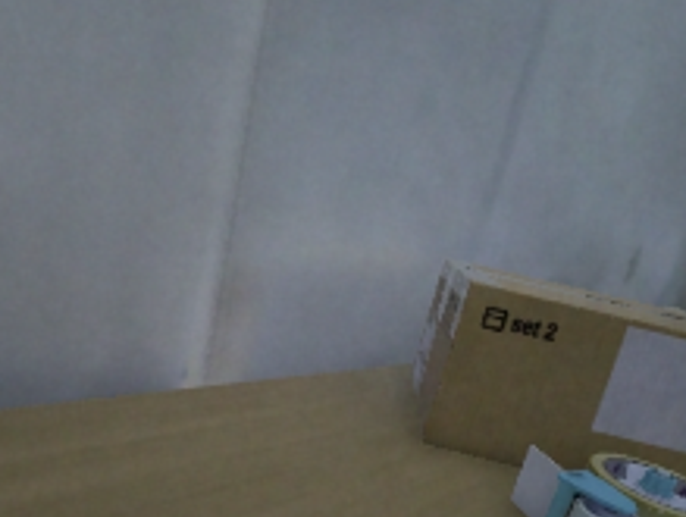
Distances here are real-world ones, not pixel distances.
Distance of point (286, 421) relative to point (574, 396)? -> 0.268 meters
From the camera, how far is point (92, 449)? -> 0.359 meters
Work out how far point (612, 365) is from point (299, 396). -> 0.301 meters
